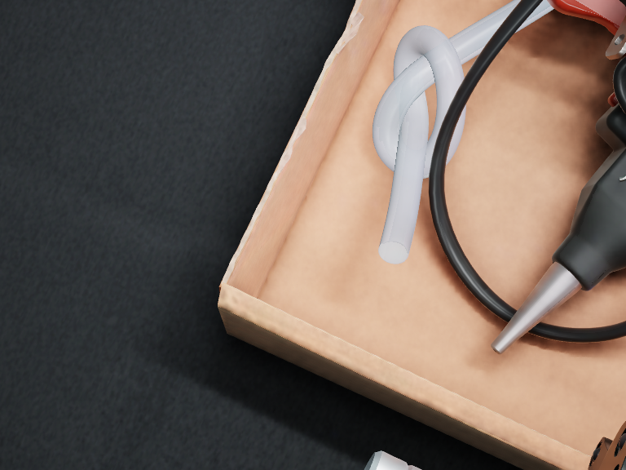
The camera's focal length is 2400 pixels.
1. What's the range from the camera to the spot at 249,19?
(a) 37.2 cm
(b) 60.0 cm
b
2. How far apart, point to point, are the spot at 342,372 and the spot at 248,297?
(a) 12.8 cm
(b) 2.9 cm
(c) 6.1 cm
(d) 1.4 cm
b
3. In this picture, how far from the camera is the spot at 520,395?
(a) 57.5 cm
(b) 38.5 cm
a
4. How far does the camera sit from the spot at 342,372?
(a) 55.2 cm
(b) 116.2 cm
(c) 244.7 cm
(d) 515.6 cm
a
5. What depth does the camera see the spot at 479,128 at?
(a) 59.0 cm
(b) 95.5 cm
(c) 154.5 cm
a
